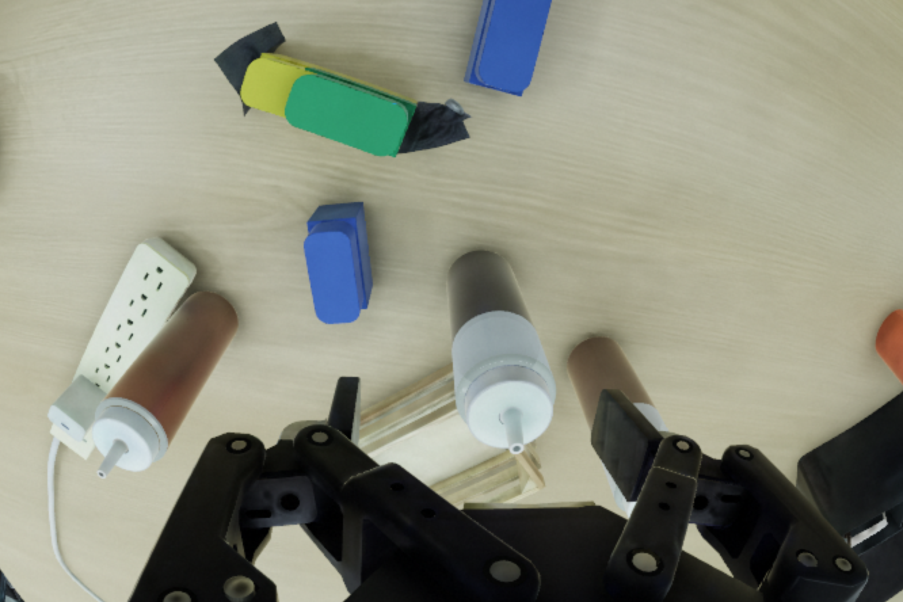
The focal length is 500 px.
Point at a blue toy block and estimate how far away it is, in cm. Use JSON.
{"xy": [345, 300], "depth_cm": 29.9}
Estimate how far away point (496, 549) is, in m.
0.074
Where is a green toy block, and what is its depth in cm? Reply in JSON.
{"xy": [339, 102], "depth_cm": 22.3}
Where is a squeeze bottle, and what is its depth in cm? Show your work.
Pixel: (505, 322)
Edges: (451, 340), (532, 323)
Apparent size = √((532 - 451)² + (340 - 323)²) = 83 px
Real size ≈ 4.4 cm
Distance = focal length × real size / apparent size = 500 × 4.4 / 83 = 26.5 cm
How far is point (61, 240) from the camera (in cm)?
34.8
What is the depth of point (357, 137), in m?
0.232
